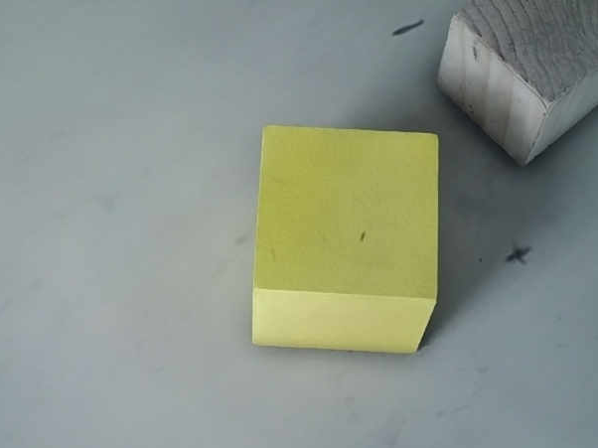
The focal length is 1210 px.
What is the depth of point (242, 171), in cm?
47.2
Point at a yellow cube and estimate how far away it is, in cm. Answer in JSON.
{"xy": [340, 256], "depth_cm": 39.3}
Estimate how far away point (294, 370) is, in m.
0.443
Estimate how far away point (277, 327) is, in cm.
42.5
